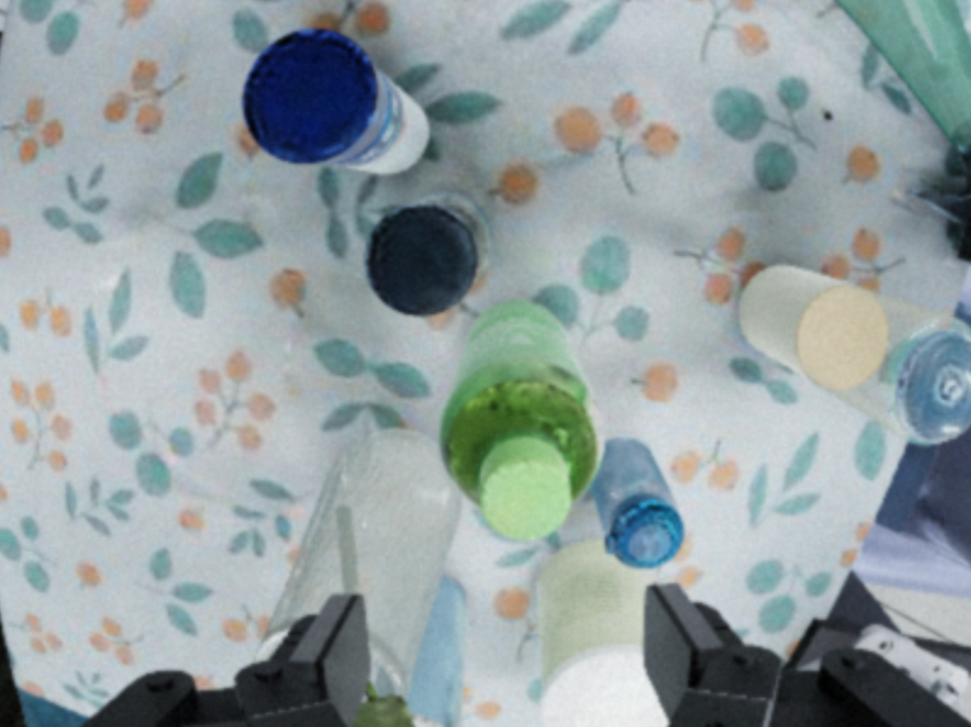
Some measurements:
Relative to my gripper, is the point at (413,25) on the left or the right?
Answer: Left
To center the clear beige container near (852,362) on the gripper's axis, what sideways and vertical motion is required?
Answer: Right: 0.147 meters / up: 0.059 meters
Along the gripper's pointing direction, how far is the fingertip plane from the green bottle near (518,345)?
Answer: 0.131 meters
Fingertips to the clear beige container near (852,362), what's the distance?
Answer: 0.196 meters
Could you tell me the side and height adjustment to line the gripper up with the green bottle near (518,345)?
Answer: Right: 0.007 meters / up: 0.063 meters
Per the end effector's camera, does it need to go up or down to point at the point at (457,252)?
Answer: Up
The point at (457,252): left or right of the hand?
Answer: Left
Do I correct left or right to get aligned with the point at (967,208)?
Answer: Right
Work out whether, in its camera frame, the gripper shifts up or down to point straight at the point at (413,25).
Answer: Up
